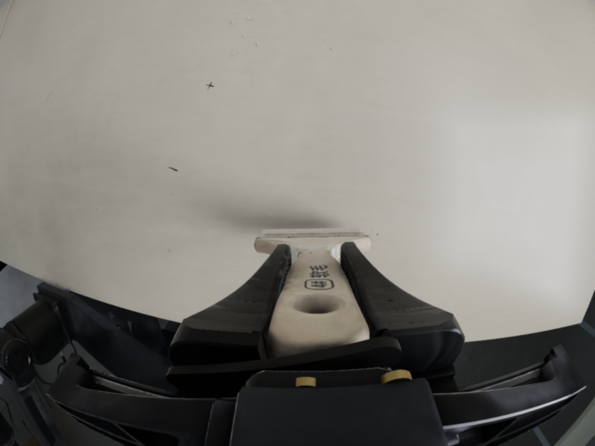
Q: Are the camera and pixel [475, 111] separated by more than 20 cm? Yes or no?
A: yes
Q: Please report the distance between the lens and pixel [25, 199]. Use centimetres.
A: 32.8 cm
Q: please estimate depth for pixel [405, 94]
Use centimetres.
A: 26.3 cm
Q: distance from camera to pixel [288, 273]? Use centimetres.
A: 10.6 cm
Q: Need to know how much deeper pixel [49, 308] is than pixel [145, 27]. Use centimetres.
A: 5.1 cm
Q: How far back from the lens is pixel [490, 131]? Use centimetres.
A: 26.2 cm
